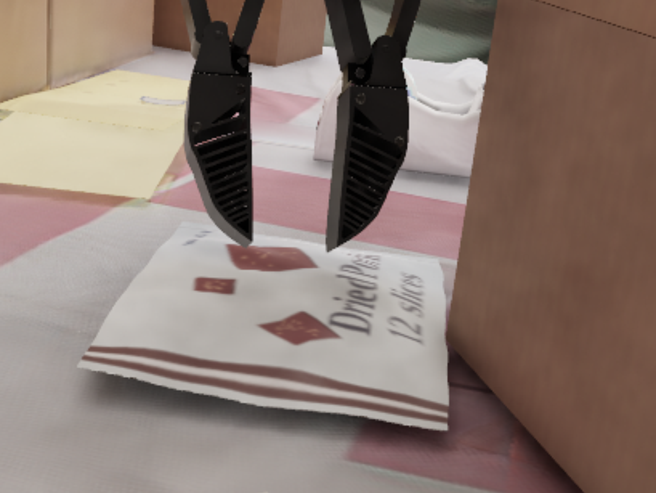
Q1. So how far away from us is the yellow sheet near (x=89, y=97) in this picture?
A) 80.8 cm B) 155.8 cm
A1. A

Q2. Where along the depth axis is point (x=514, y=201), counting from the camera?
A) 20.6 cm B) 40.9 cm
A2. B

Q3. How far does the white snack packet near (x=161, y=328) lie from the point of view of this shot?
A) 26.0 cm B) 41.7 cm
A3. B

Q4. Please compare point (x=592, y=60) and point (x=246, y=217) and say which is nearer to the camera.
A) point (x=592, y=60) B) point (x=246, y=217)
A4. A

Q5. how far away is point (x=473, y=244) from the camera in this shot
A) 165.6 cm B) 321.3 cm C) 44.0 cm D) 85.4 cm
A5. C

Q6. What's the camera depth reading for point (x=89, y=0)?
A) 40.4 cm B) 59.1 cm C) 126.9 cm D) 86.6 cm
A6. D

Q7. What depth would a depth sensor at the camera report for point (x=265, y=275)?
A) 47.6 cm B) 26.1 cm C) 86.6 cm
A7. A

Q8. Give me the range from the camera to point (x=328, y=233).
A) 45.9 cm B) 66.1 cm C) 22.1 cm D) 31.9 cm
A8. A

